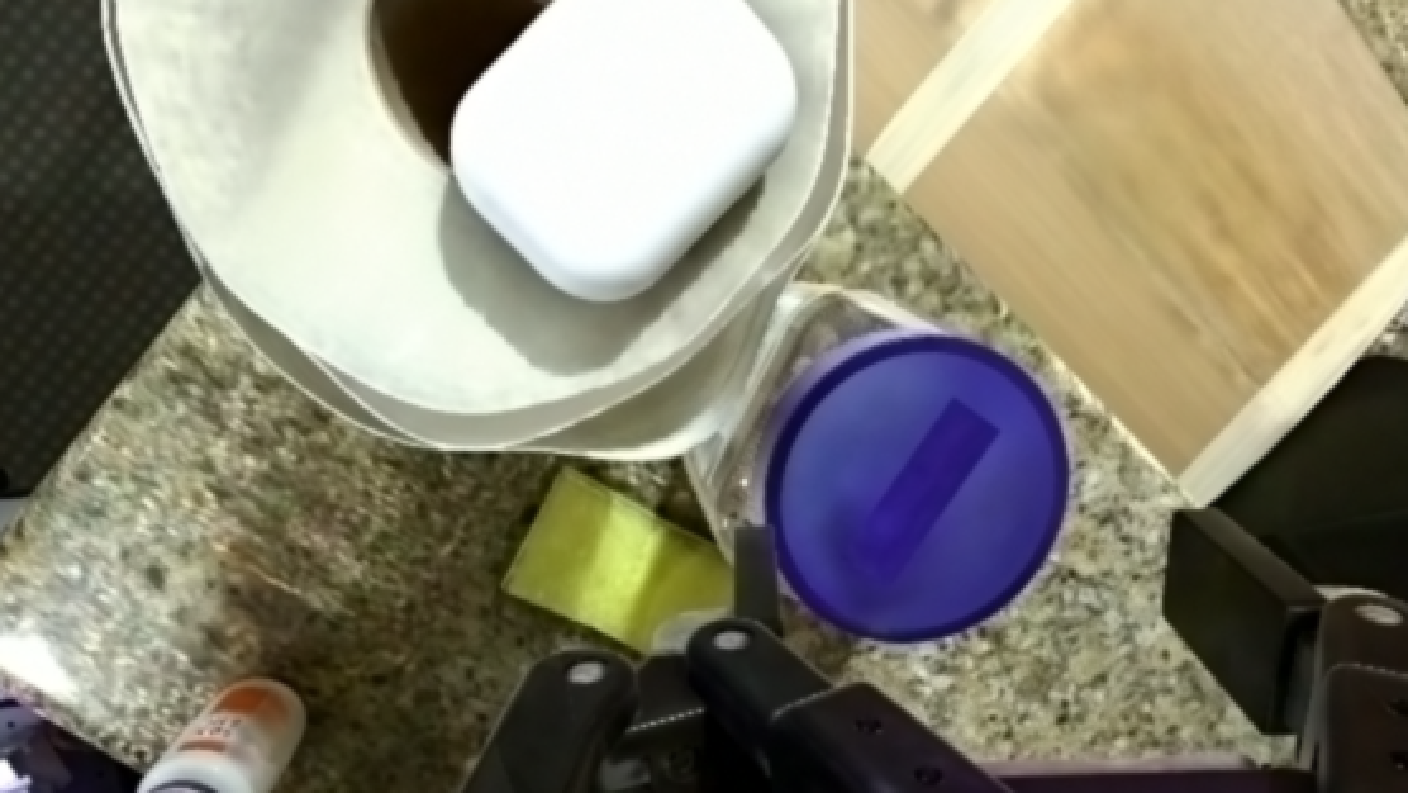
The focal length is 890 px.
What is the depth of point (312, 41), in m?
0.160
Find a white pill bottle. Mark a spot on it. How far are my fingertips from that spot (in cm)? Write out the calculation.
Where the fingertips would meet: at (963, 548), depth ≈ 16.8 cm
White pill bottle: at (203, 763), depth ≈ 38.9 cm
Ahead = object depth − fingertip depth = 38.9 − 16.8 = 22.1 cm
Right of the fingertips ≈ -27.6 cm
Down from the fingertips ≈ 11.1 cm
Distance = √(ahead² + right² + down²) = √(22.1² + (-27.6)² + 11.1²) = 37.1 cm
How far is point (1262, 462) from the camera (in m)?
0.635
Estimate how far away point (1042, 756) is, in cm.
55.7
